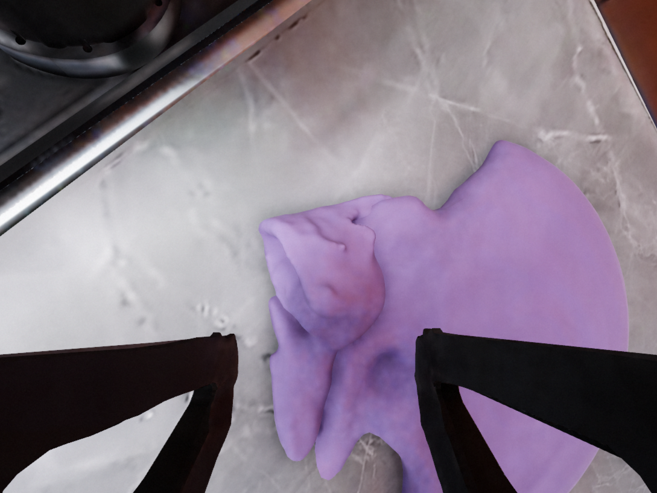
**Question:** Estimate depth: the spot at pixel column 247, row 371.
(1) 28.9cm
(2) 13.4cm
**Answer:** 2

**Question:** Find the real distance, not the image one, between the spot at pixel column 125, row 446 and the spot at pixel column 397, row 271.
(1) 13.3cm
(2) 6.7cm
(3) 3.3cm
(4) 1.7cm
**Answer:** 1

**Question:** Calculate the distance from the spot at pixel column 136, row 108 to the spot at pixel column 414, row 268.
(1) 24.7cm
(2) 13.3cm
**Answer:** 2

**Question:** What's the camera depth reading for the spot at pixel column 136, row 108?
(1) 30.9cm
(2) 19.5cm
(3) 7.7cm
(4) 12.3cm
**Answer:** 4

**Question:** Camera-to-spot at pixel column 397, row 271 range?
(1) 3.3cm
(2) 12.7cm
(3) 6.5cm
**Answer:** 2

**Question:** Please report the distance between the lens and the spot at pixel column 213, row 99.
(1) 6.8cm
(2) 12.9cm
**Answer:** 2

**Question:** What's the depth to the spot at pixel column 140, row 441?
(1) 12.2cm
(2) 6.8cm
**Answer:** 1

